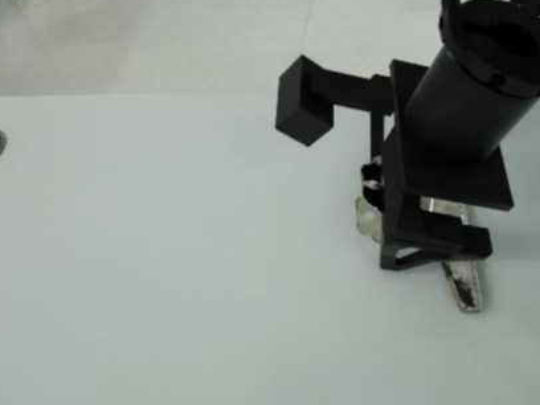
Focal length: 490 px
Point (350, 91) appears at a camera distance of 26.9 cm.
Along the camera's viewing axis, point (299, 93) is 26.4 cm out.
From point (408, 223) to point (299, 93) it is 9.3 cm.
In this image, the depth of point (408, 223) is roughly 26.9 cm.
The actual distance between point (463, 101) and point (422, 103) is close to 2.8 cm.
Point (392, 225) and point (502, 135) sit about 7.6 cm from each other.
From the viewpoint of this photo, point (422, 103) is 26.8 cm away.
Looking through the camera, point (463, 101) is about 24.4 cm away.
